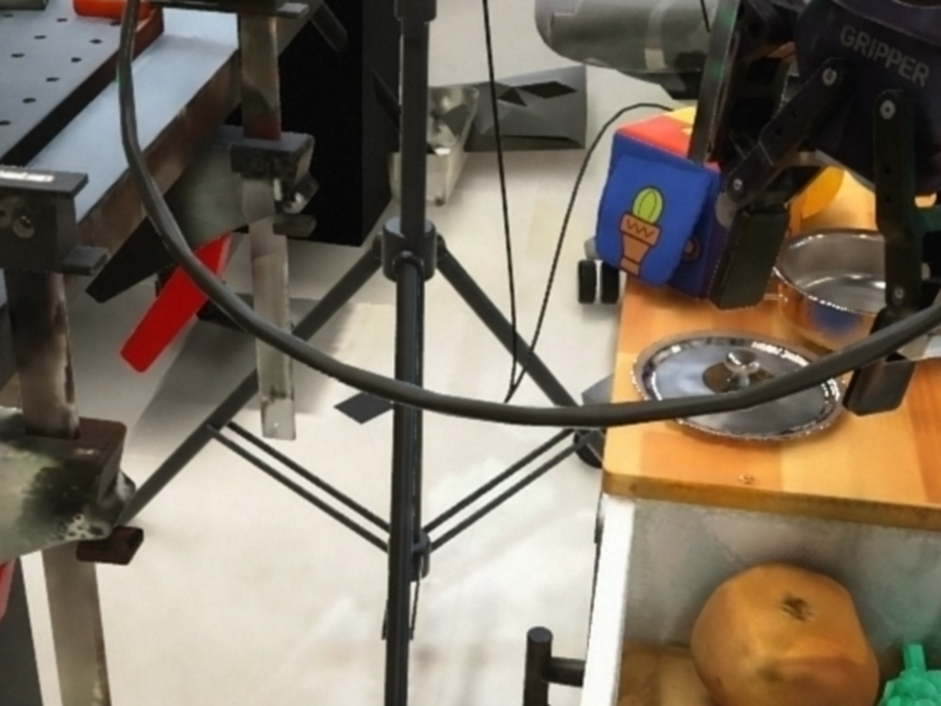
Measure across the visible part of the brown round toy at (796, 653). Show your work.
Physical span: about 7.1 cm
Edges: (707, 690), (861, 627)
Span in the image = sqrt((861 - 707)^2 + (690 - 627)^2) = 166 px
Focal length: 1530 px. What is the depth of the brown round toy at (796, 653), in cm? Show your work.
Depth = focal length * physical span / span in the image = 1530 * 7.1 / 166 = 65.4 cm
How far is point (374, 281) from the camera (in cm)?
206.8
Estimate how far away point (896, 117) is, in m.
0.45
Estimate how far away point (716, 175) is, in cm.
75.9
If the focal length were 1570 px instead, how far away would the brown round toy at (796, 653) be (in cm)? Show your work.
Depth = focal length * physical span / span in the image = 1570 * 7.1 / 166 = 67.2 cm
